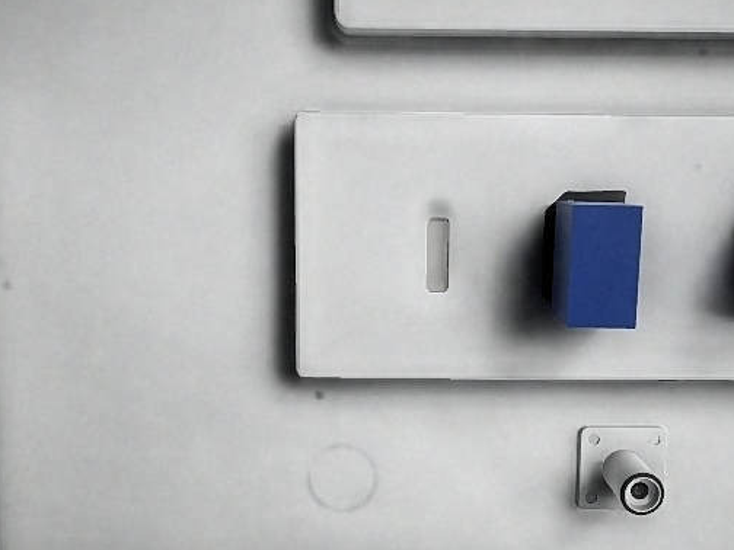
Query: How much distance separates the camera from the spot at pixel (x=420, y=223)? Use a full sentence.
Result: The camera is separated from the spot at pixel (x=420, y=223) by 7.2 inches.
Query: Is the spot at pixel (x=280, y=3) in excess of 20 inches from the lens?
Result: No.
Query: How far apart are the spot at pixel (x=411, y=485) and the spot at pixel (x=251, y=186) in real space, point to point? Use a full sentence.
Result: In the real scene, the spot at pixel (x=411, y=485) and the spot at pixel (x=251, y=186) are separated by 2.7 inches, point to point.
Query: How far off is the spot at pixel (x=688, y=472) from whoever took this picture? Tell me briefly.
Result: The depth of the spot at pixel (x=688, y=472) is 7.7 inches.
